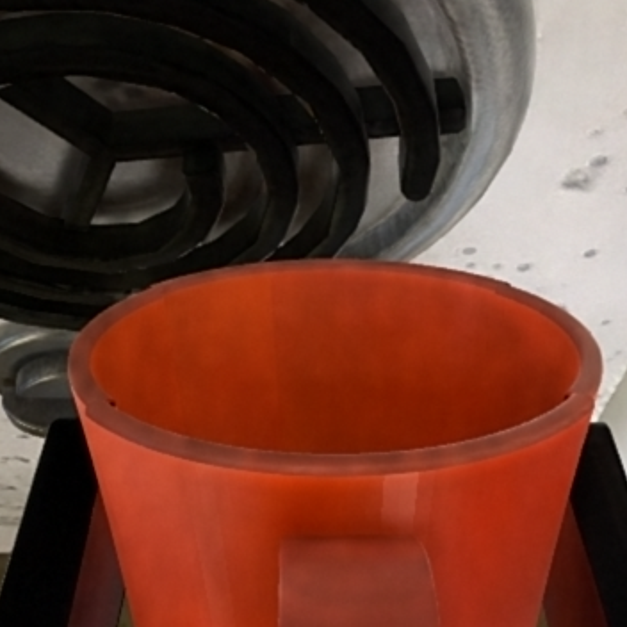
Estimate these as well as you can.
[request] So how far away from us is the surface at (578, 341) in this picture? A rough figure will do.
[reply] 0.10 m
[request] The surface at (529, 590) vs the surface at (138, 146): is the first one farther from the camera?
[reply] Nope
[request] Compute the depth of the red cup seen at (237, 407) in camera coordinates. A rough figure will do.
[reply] 0.13 m
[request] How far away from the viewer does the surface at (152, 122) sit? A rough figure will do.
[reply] 0.14 m
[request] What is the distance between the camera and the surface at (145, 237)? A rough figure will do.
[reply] 0.16 m
